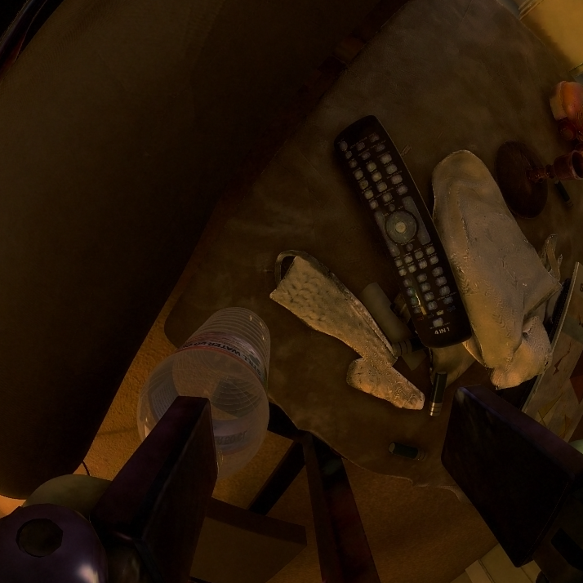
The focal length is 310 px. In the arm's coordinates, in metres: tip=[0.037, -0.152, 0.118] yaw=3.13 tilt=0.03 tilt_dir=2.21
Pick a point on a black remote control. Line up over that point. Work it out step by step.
Black remote control: at (408, 242)
Where the gripper would land: (291, 296)
Gap right in the picture ≈ 0.092 m
Gap up in the picture ≈ 0.049 m
Picture right, in the arm's axes = (cos(yaw), sin(yaw)) = (cos(3.13), sin(3.13)) = (-1.000, 0.012)
Picture up, in the arm's axes = (-sin(yaw), cos(yaw)) = (-0.012, -1.000)
Move = gap right * picture right + gap up * picture up = 0.092 * (-1.000, 0.012) + 0.049 * (-0.012, -1.000) = (-0.093, -0.048) m
Target = tip + move = (0.037, -0.152) + (-0.093, -0.048) = (-0.056, -0.200) m
Distance to move = sqrt((-0.093)^2 + (-0.048)^2) = 0.105 m
Already lined up (within 0.02 m)? 0.105 >= 0.02, so no
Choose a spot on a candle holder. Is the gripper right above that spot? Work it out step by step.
Candle holder: at (530, 191)
Where the gripper would land: (291, 296)
Gap right in the picture ≈ 0.269 m
Gap up in the picture ≈ 0.115 m
Picture right, in the arm's axes = (cos(yaw), sin(yaw)) = (cos(3.13), sin(3.13)) = (-1.000, 0.012)
Picture up, in the arm's axes = (-sin(yaw), cos(yaw)) = (-0.012, -1.000)
Move = gap right * picture right + gap up * picture up = 0.269 * (-1.000, 0.012) + 0.115 * (-0.012, -1.000) = (-0.270, -0.112) m
Target = tip + move = (0.037, -0.152) + (-0.270, -0.112) = (-0.233, -0.264) m
Distance to move = sqrt((-0.270)^2 + (-0.112)^2) = 0.292 m
Lined up (within 0.02 m)? 0.292 >= 0.02, so no
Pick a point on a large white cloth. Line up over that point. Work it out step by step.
Large white cloth: at (512, 349)
Where the gripper would land: (291, 296)
Gap right in the picture ≈ 0.175 m
Gap up in the picture ≈ -0.034 m
Picture right, in the arm's axes = (cos(yaw), sin(yaw)) = (cos(3.13), sin(3.13)) = (-1.000, 0.012)
Picture up, in the arm's axes = (-sin(yaw), cos(yaw)) = (-0.012, -1.000)
Move = gap right * picture right + gap up * picture up = 0.175 * (-1.000, 0.012) + (-0.034) * (-0.012, -1.000) = (-0.175, 0.036) m
Target = tip + move = (0.037, -0.152) + (-0.175, 0.036) = (-0.138, -0.116) m
Distance to move = sqrt((-0.175)^2 + 0.036^2) = 0.179 m
Already lined up (within 0.02 m)? 0.179 >= 0.02, so no
